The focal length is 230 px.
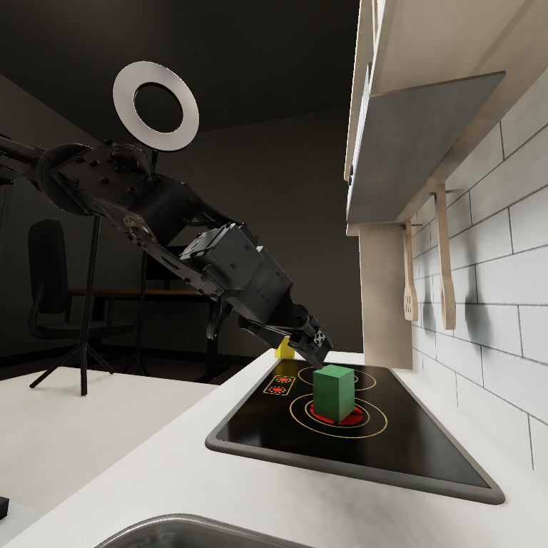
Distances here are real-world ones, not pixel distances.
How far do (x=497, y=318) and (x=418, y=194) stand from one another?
19.0 cm

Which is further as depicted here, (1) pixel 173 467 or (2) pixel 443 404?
(2) pixel 443 404

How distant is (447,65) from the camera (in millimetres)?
143

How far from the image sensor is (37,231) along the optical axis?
4.665 ft

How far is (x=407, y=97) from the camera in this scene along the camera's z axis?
164 millimetres

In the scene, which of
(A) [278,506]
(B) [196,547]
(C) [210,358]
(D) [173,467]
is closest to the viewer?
(B) [196,547]

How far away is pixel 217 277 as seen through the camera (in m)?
0.137

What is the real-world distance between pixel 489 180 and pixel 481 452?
21.7cm

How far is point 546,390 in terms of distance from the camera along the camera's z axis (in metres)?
0.147

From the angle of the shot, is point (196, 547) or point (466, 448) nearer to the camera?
point (196, 547)

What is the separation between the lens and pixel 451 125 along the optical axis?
188 mm

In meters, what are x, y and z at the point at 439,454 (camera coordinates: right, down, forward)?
(0.119, 0.130, 0.167)

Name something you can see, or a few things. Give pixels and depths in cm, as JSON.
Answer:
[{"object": "wooden spoon", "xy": [442, 225], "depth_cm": 23.7}, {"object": "wooden slotted spatula", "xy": [412, 296], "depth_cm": 32.8}, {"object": "green block", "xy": [336, 403], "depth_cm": 21.0}]

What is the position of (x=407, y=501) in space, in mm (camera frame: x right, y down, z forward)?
(75, 128, 131)

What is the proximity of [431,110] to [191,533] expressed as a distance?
0.295 meters

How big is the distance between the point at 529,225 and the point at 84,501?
32.0 cm

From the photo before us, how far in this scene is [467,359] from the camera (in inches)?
9.17

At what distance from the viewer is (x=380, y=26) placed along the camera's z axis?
0.125 metres
